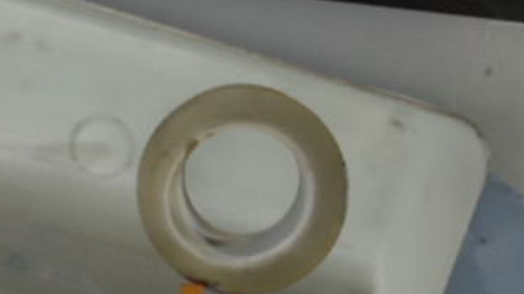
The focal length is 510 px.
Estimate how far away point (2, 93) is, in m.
0.172
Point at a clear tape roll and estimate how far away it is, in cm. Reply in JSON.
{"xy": [204, 263], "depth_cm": 15.3}
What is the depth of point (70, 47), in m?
0.170
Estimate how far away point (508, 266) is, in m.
0.172
